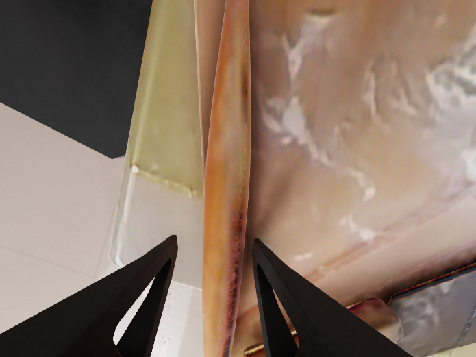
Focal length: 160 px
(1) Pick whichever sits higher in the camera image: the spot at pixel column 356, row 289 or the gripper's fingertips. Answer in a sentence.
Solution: In the camera image, the gripper's fingertips appear higher than the spot at pixel column 356, row 289.
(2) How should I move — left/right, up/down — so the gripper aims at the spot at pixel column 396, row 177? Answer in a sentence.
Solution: Along its own axes, the gripper should go toward the spot at pixel column 396, row 177 by 114 mm to the right and 44 mm up.
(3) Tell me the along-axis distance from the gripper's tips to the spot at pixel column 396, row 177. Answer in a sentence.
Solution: Counting only the direction the gripper points, the spot at pixel column 396, row 177 is ahead of the jaw tips by 14 mm.
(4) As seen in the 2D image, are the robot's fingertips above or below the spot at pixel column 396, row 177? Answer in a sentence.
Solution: In the 2D image, the robot's fingertips are below the spot at pixel column 396, row 177.
